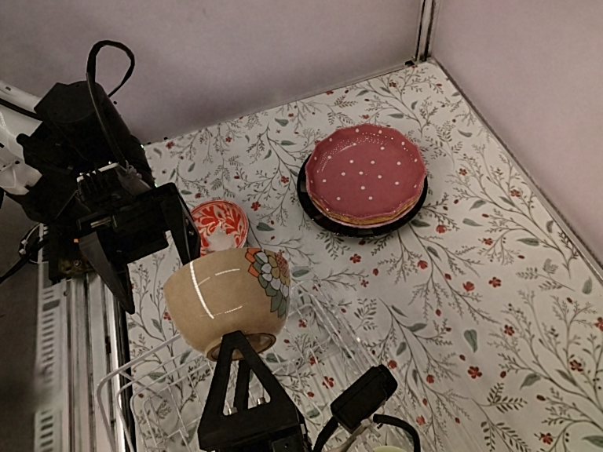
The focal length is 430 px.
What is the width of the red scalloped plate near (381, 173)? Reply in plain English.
Edge to edge, the red scalloped plate near (381, 173) spans about 19.4 centimeters.
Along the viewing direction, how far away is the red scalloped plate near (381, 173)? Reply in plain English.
Looking through the camera, the red scalloped plate near (381, 173) is about 71.5 centimeters away.
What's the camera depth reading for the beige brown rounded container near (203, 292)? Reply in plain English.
The distance between the lens and the beige brown rounded container near (203, 292) is 33.9 centimeters.
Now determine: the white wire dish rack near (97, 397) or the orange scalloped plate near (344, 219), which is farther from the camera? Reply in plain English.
Of the pair the white wire dish rack near (97, 397) and the orange scalloped plate near (344, 219), the one farther out is the orange scalloped plate.
